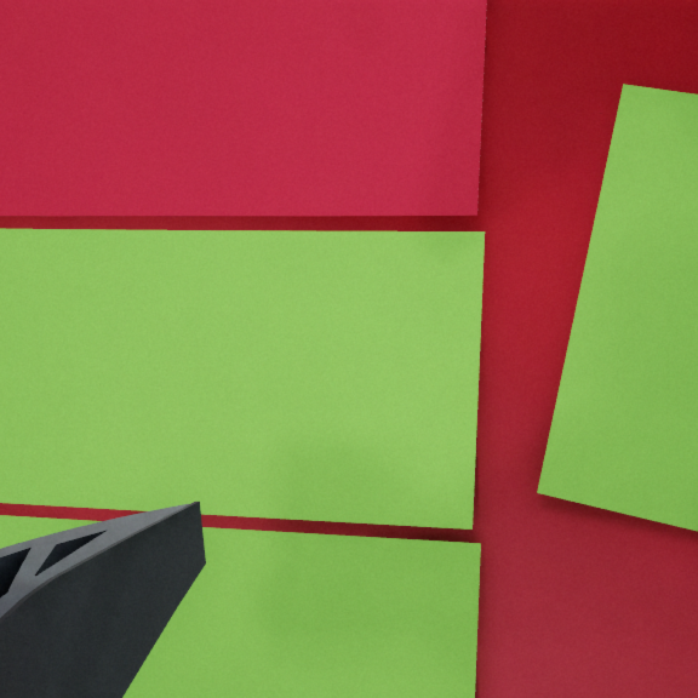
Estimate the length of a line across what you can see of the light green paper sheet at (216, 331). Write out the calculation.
Real size: about 7.4 cm
Edges: (215, 515), (217, 230)
Size in the image = sqrt((217 - 215)^2 + (515 - 230)^2) = 285 px
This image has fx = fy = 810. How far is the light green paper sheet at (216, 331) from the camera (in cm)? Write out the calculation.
Distance from the camera = focal length * real size / size in the image = 810 * 7.4 / 285 = 21.0 cm
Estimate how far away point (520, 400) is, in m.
0.194
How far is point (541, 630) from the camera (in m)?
0.181
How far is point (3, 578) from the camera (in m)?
0.099
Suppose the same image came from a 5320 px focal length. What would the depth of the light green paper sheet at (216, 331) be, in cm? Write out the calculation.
Distance from the camera = focal length * real size / size in the image = 5320 * 7.4 / 285 = 138.1 cm
